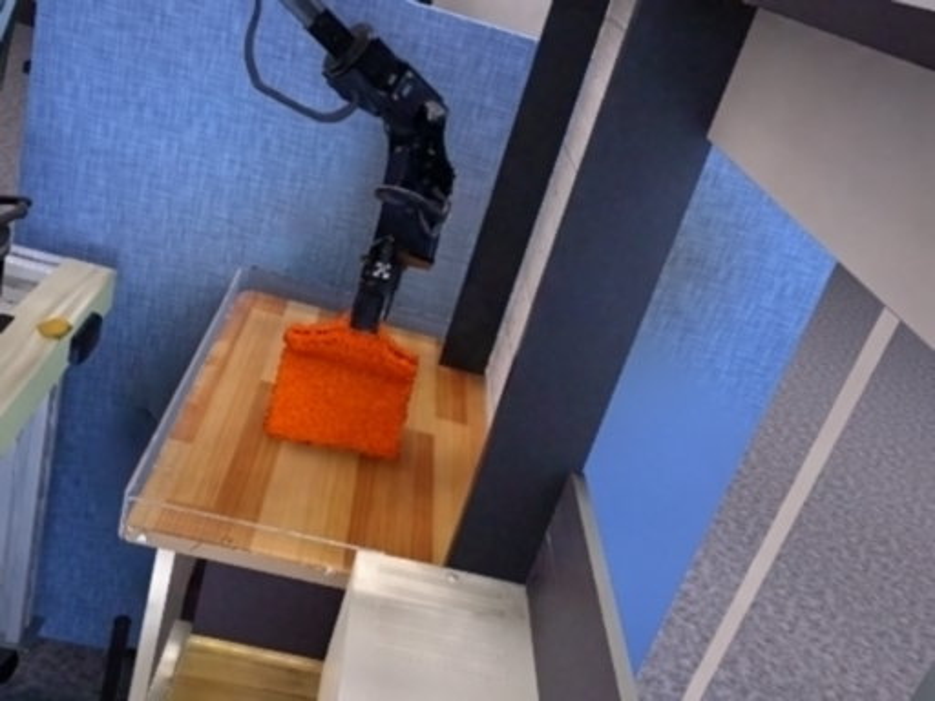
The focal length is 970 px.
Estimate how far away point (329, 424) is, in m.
0.737
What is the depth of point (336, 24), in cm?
67.9
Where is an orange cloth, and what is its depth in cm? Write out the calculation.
Position in the image: (344, 371)
Opposite edges: (279, 366), (408, 394)
Size in the image = sqrt((408 - 279)^2 + (394 - 366)^2) = 132 px
Physical size ≈ 10.1 cm
Distance from the camera = focal length * physical size / size in the image = 970 * 10.1 / 132 = 74.2 cm
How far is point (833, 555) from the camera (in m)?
1.916
